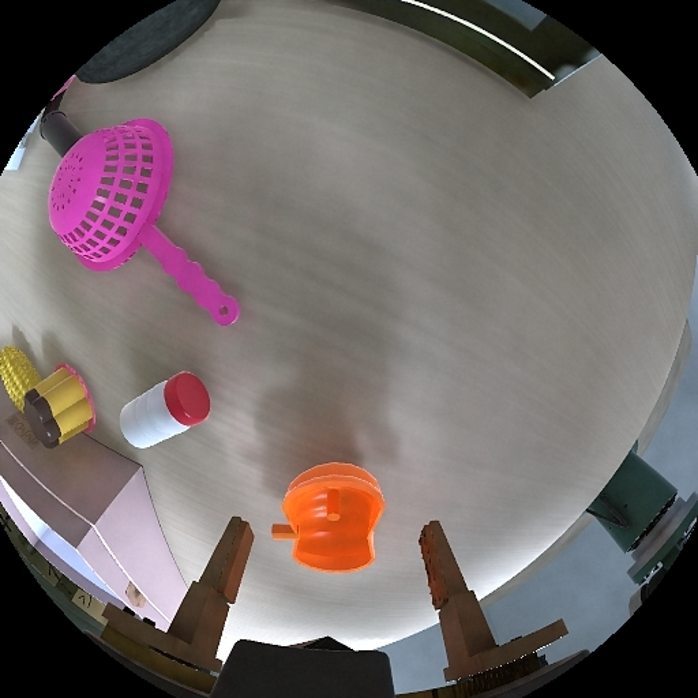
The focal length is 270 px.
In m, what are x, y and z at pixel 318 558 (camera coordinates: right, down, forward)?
(-0.015, 0.101, 0.102)

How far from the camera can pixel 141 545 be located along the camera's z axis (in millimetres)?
101

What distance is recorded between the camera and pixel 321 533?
111 mm

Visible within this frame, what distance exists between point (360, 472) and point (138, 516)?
144 millimetres

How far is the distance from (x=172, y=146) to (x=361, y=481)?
0.495ft

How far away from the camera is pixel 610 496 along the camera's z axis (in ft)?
0.568

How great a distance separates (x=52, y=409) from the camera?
0.072 m

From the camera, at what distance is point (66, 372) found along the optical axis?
0.299 feet

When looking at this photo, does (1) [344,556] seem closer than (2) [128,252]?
No

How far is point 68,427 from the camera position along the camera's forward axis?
8.1cm

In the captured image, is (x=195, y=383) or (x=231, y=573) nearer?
(x=231, y=573)

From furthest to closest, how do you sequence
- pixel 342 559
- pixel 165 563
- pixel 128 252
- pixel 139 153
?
pixel 165 563 → pixel 342 559 → pixel 128 252 → pixel 139 153

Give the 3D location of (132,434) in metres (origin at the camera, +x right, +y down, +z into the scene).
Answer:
(-0.090, 0.036, 0.083)

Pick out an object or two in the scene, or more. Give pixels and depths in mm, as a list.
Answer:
- pink toy strainer [158, 181]: 74 mm
- yellow pudding toy [67, 411]: 83 mm
- white toy bottle [156, 423]: 81 mm
- orange plastic toy [341, 522]: 116 mm

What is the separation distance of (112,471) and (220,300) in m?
0.123

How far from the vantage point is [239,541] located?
7.6cm

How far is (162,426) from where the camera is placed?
82 mm

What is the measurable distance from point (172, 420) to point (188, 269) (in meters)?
0.057
